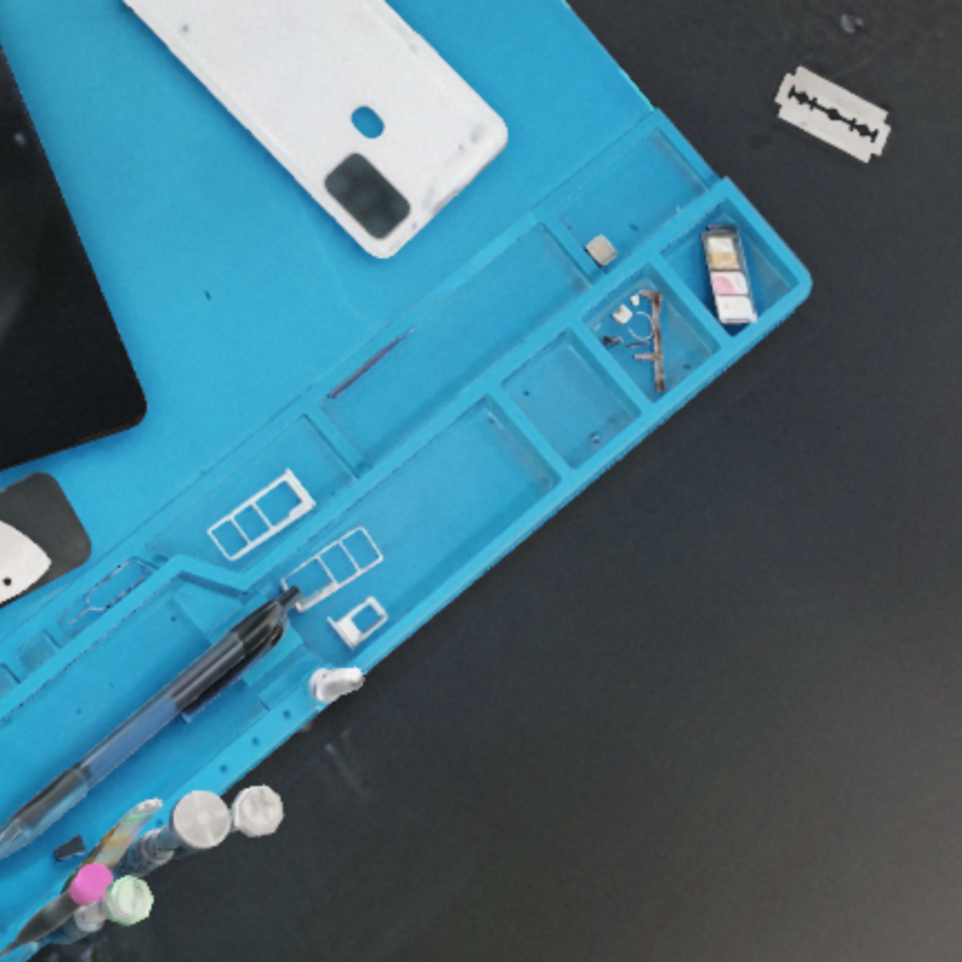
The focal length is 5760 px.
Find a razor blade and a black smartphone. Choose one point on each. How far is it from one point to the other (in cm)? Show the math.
Razor blade: pixel (825, 90), depth ≈ 207.2 cm
Black smartphone: pixel (45, 359), depth ≈ 194.9 cm
Offset across the image ≈ 29.4 cm
Depth offset = 207.2 - 194.9 = 12.3 cm
Total distance = sqrt(offset across the image^2 + depth offset^2) = sqrt(29.4^2 + 12.3^2) = 31.9 cm
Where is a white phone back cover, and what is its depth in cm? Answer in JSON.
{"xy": [312, 76], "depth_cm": 201.3}
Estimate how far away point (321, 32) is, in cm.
201.9
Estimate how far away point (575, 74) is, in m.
2.045
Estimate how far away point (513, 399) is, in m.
2.002
